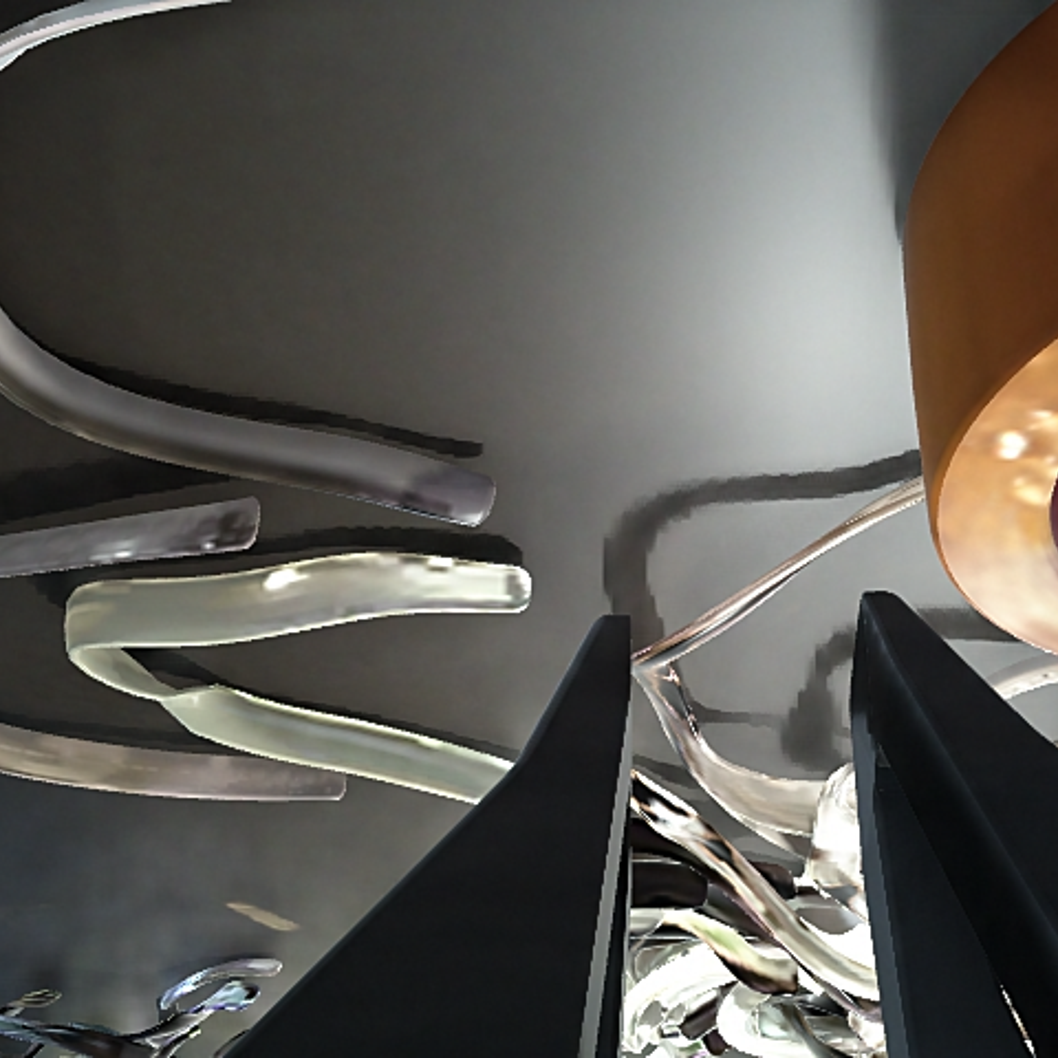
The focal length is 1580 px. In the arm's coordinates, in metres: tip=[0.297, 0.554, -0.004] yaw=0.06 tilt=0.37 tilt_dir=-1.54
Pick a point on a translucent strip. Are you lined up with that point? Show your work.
Translucent strip: at (331, 578)
Going straight down, the gripper lands at: (727, 116)
Gap right in the image ~ -0.061 m
Gap up in the image ~ -0.101 m
Image right, in the arm's axes = (cos(yaw), sin(yaw)) = (cos(0.06), sin(0.06)) = (0.998, 0.060)
Image up, in the arm's axes = (-sin(yaw), cos(yaw)) = (-0.060, 0.998)
Move = gap right * image right + gap up * image up = -0.061 * (0.998, 0.060) + (-0.101) * (-0.060, 0.998) = (-0.055, -0.104) m
Target = tip + move = (0.297, 0.554) + (-0.055, -0.104) = (0.242, 0.450) m
Distance to move = sqrt((-0.055)**2 + (-0.104)**2) = 0.118 m
Lined up (within 0.02 m)? 0.118 >= 0.02, so no
